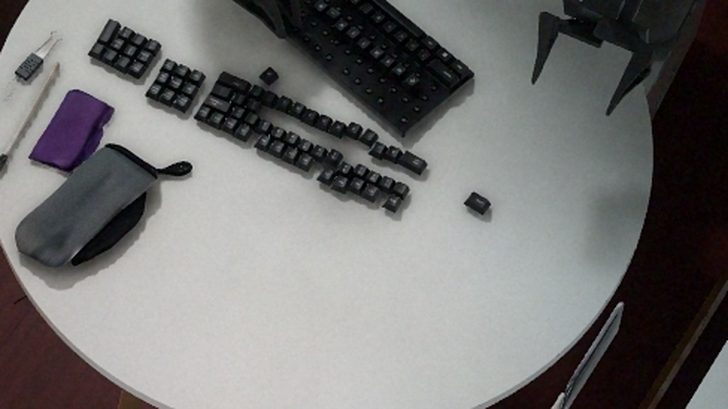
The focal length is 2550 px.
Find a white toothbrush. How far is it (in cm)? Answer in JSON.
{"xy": [2, 160], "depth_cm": 302.8}
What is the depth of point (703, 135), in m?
3.935
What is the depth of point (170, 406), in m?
2.897
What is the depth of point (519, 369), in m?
2.921
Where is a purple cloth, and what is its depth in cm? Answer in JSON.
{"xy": [75, 126], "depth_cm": 305.0}
